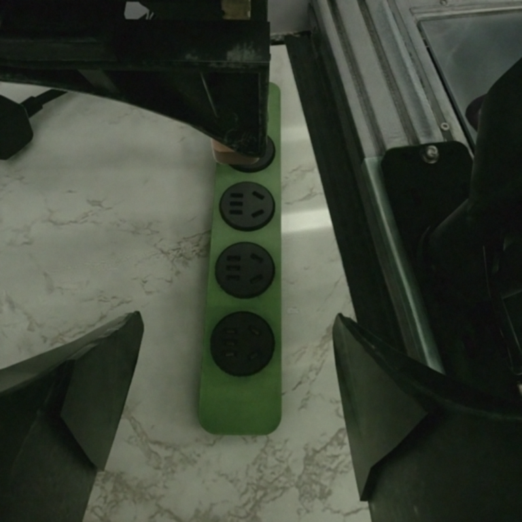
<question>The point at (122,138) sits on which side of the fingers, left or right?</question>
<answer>Left.</answer>
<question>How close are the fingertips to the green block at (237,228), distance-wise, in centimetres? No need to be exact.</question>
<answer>Approx. 10 cm.</answer>
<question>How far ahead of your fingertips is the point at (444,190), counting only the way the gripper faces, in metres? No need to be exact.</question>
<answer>Approx. 0.14 m.</answer>
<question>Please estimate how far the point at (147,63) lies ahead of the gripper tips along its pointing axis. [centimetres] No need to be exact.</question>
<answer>Approx. 5 cm.</answer>
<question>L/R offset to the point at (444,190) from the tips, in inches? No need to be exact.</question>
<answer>6 in to the right.</answer>
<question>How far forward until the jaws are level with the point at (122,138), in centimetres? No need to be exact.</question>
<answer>Approx. 19 cm.</answer>
